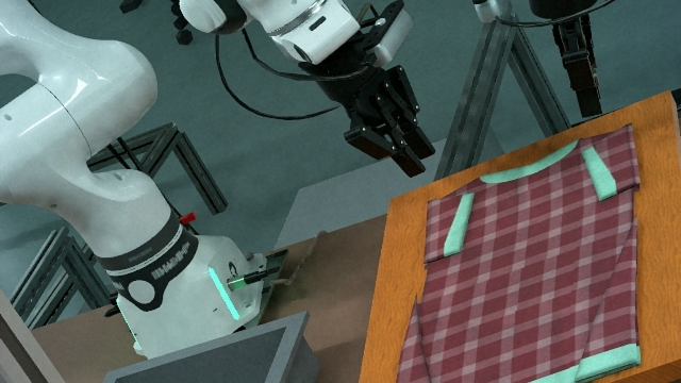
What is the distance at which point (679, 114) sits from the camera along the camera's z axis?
2422 mm

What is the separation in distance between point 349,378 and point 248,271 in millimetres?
339

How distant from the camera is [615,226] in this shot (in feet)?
5.713

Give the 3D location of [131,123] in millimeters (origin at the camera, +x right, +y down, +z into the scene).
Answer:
(-254, -82, 2060)

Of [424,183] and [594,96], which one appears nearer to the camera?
[594,96]

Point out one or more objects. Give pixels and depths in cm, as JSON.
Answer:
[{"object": "shirt dress", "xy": [553, 297], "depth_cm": 168.3}]

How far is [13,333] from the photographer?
3.055ft

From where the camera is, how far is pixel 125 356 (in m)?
2.278

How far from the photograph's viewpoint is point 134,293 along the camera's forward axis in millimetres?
2102

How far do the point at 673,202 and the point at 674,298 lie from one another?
174mm

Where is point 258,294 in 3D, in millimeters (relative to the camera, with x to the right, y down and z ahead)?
(-106, 132, 2178)

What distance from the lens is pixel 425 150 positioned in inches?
76.63

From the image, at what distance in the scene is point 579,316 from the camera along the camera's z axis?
1631mm

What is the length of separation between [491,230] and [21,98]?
0.587 metres

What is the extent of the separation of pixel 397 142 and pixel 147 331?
0.450 meters

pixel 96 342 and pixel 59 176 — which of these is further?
pixel 96 342

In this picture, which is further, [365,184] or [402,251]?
[365,184]

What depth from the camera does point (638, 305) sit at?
1.606 meters
